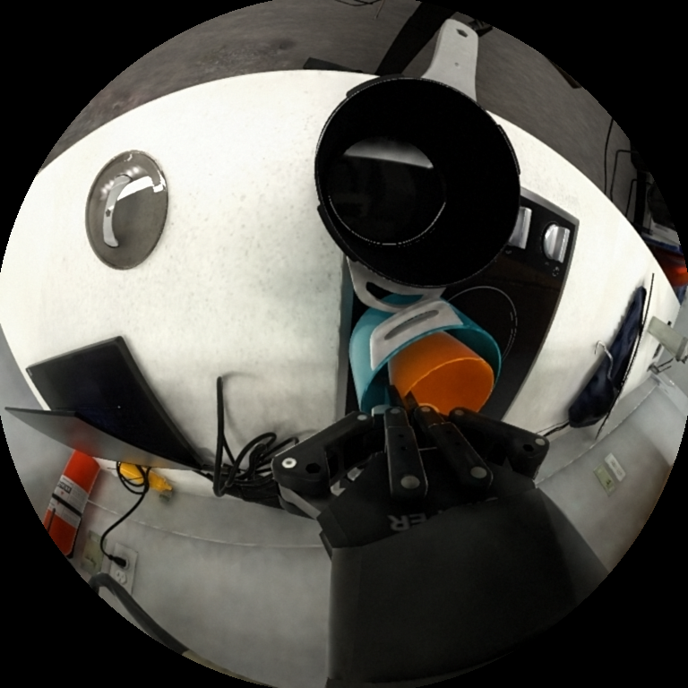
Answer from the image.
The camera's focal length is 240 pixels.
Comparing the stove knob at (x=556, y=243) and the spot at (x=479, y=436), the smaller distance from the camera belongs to the spot at (x=479, y=436).
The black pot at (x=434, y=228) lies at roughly 172 mm from the camera.
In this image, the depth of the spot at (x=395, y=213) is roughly 166 mm.
